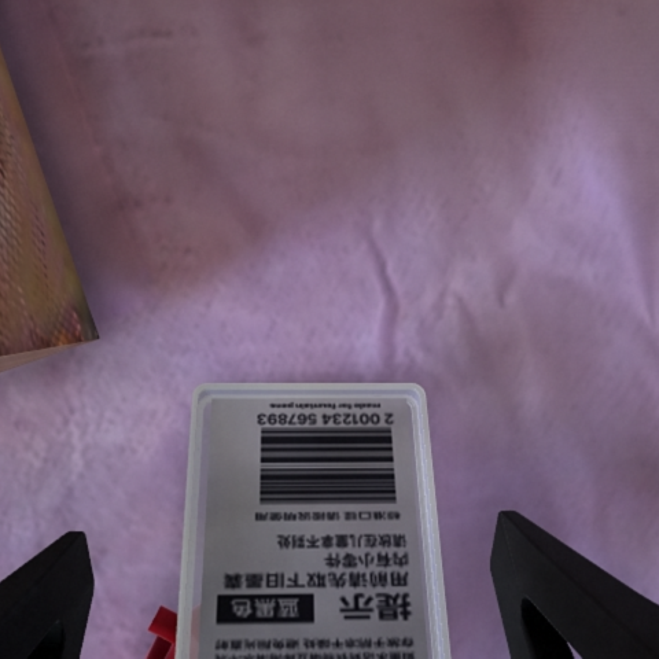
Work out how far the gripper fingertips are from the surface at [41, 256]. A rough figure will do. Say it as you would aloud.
Seven centimetres.
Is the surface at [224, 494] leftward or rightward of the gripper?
Left.
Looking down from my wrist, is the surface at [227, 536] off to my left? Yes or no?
Yes.
